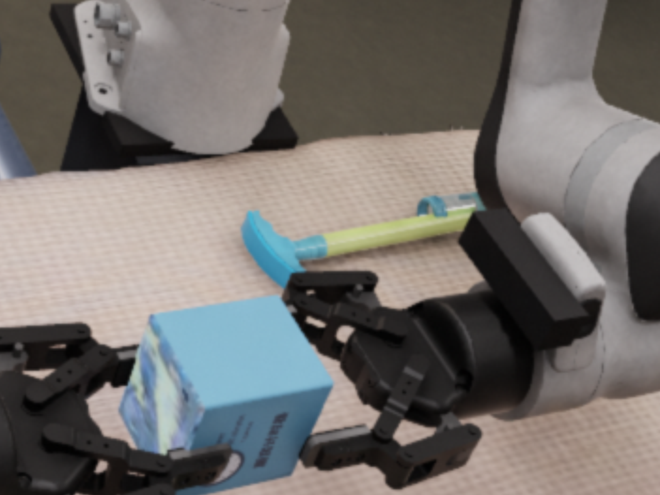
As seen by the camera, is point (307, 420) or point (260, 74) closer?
point (307, 420)

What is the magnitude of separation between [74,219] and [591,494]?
0.450m

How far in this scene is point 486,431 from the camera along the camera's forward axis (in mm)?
1186

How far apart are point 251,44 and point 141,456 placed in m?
0.557

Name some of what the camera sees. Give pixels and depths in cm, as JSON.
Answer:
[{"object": "small blue box", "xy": [277, 377], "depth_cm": 81.7}]

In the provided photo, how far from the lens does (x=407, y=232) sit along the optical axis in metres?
1.305

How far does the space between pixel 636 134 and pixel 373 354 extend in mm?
213

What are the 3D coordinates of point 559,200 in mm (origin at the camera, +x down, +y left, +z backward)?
(-29, -142, -968)

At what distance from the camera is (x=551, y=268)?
35.53 inches

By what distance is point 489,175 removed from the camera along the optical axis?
3.351ft

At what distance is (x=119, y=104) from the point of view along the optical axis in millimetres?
1314

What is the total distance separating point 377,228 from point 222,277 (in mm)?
147

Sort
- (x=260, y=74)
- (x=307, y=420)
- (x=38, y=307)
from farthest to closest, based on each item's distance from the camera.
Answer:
1. (x=260, y=74)
2. (x=38, y=307)
3. (x=307, y=420)

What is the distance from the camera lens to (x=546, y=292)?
34.80 inches

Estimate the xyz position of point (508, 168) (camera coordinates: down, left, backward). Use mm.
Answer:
(-51, -115, -1006)

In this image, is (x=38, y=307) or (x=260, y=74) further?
(x=260, y=74)

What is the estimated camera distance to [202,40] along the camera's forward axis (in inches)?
49.65

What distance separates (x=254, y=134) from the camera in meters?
1.351
